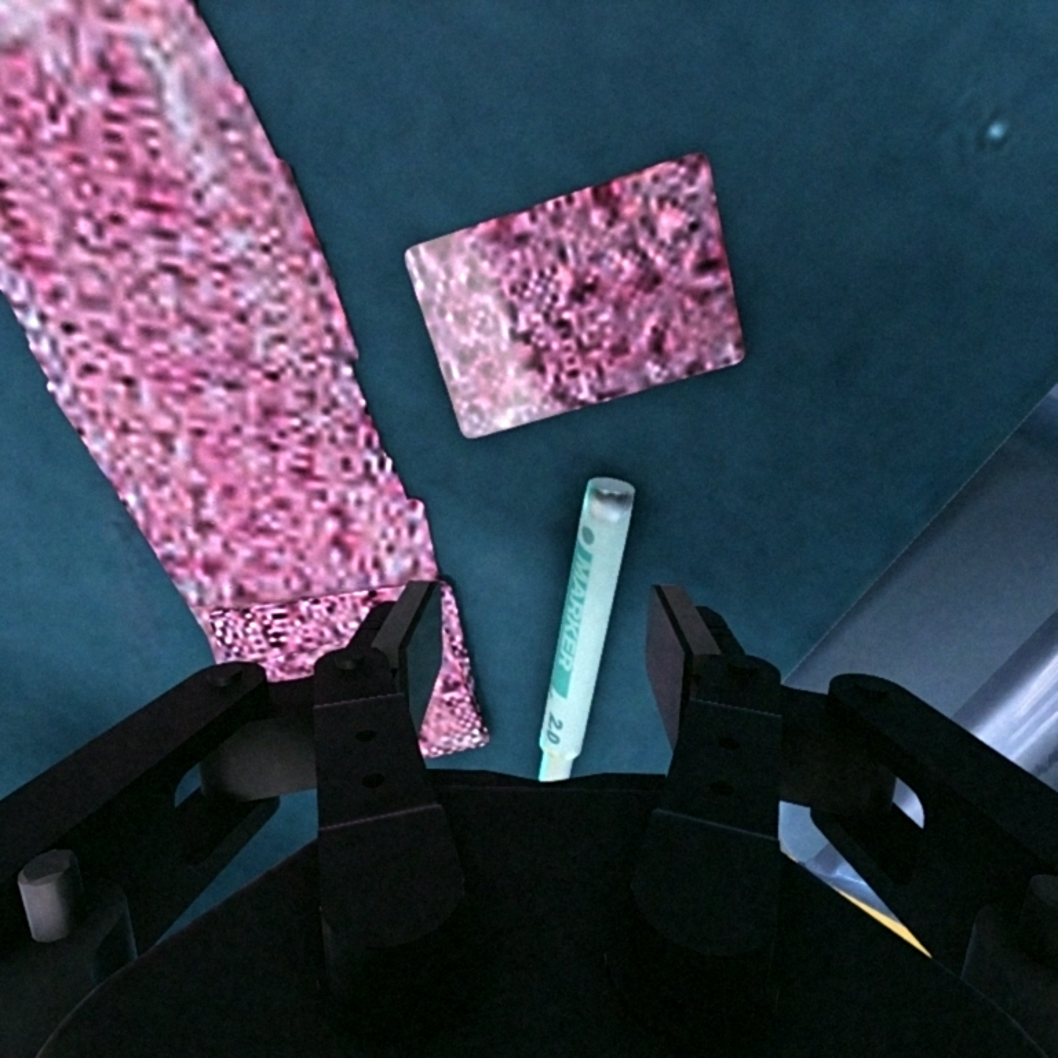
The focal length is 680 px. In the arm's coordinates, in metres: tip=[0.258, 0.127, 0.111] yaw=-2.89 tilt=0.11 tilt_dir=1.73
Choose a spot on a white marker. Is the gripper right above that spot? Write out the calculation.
White marker: pixel (595, 580)
Spot straight below the gripper: (547, 510)
Gap right in the image ≈ 0.016 m
Gap up in the image ≈ -0.018 m
Image right, in the arm's axes = (cos(yaw), sin(yaw)) = (cos(-2.89), sin(-2.89)) = (-0.969, -0.249)
Image up, in the arm's axes = (-sin(yaw), cos(yaw)) = (0.249, -0.969)
Move = gap right × image right + gap up × image up = 0.016 × (-0.969, -0.249) + (-0.018) × (0.249, -0.969) = (-0.020, 0.013) m
Target = tip + move = (0.258, 0.127) + (-0.020, 0.013) = (0.238, 0.140) m
Length of the move = √((-0.020)² + 0.013²) = 0.024 m
Lined up (within 0.02 m)? 0.024 ≥ 0.02, so no
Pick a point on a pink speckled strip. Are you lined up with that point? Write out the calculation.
Pink speckled strip: pixel (214, 338)
Spot straight below the gripper: (547, 510)
Gap right in the image ≈ -0.101 m
Gap up in the image ≈ 0.055 m
Image right, in the arm's axes = (cos(yaw), sin(yaw)) = (cos(-2.89), sin(-2.89)) = (-0.969, -0.249)
Image up, in the arm's axes = (-sin(yaw), cos(yaw)) = (0.249, -0.969)
Move = gap right × image right + gap up × image up = -0.101 × (-0.969, -0.249) + 0.055 × (0.249, -0.969) = (0.112, -0.028) m
Target = tip + move = (0.258, 0.127) + (0.112, -0.028) = (0.370, 0.099) m
Length of the move = √(0.112² + (-0.028)²) = 0.115 m
Lined up (within 0.02 m)? 0.115 ≥ 0.02, so no
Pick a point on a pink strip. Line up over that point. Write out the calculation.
Pink strip: pixel (309, 529)
Spot straight below the gripper: (547, 510)
Gap right in the image ≈ -0.079 m
Gap up in the image ≈ -0.007 m
Image right, in the arm's axes = (cos(yaw), sin(yaw)) = (cos(-2.89), sin(-2.89)) = (-0.969, -0.249)
Image up, in the arm's axes = (-sin(yaw), cos(yaw)) = (0.249, -0.969)
Move = gap right × image right + gap up × image up = -0.079 × (-0.969, -0.249) + (-0.007) × (0.249, -0.969) = (0.075, 0.026) m
Target = tip + move = (0.258, 0.127) + (0.075, 0.026) = (0.333, 0.153) m
Length of the move = √(0.075² + 0.026²) = 0.079 m
Lined up before the move (within 0.02 m)? 0.079 ≥ 0.02, so no
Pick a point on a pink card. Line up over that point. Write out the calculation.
Pink card: pixel (550, 314)
Spot straight below the gripper: (547, 510)
Gap right in the image ≈ 0.000 m
Gap up in the image ≈ 0.062 m
Image right, in the arm's axes = (cos(yaw), sin(yaw)) = (cos(-2.89), sin(-2.89)) = (-0.969, -0.249)
Image up, in the arm's axes = (-sin(yaw), cos(yaw)) = (0.249, -0.969)
Move = gap right × image right + gap up × image up = 0.000 × (-0.969, -0.249) + 0.062 × (0.249, -0.969) = (0.015, -0.060) m
Target = tip + move = (0.258, 0.127) + (0.015, -0.060) = (0.273, 0.067) m
Length of the move = √(0.015² + (-0.060)²) = 0.062 m
Lined up before the move (within 0.02 m)? 0.062 ≥ 0.02, so no
